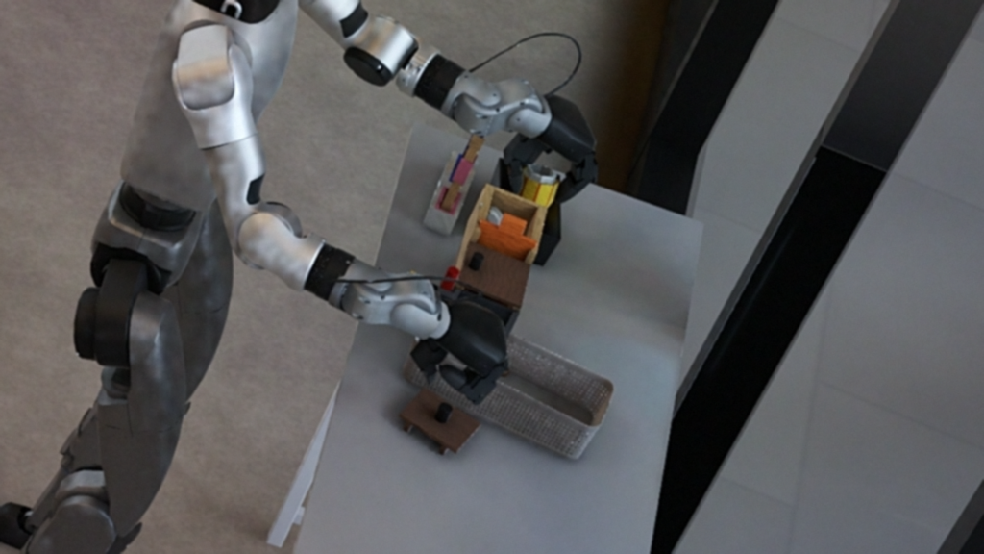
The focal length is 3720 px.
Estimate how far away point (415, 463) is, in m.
4.272
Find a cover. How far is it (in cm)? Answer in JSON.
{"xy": [433, 413], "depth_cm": 432.0}
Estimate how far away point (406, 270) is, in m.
4.524
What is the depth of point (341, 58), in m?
6.087
